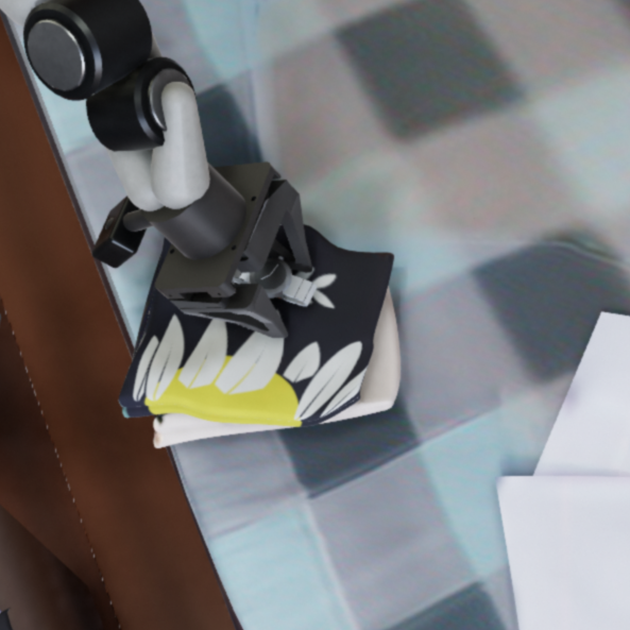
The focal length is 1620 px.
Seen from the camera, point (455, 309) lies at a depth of 1.2 m.
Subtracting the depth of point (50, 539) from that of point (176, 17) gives -0.5 m.
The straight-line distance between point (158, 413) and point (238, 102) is 0.3 m.
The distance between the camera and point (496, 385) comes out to 1.2 m.
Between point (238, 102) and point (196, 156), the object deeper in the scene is point (238, 102).
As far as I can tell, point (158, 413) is 1.2 m from the camera.
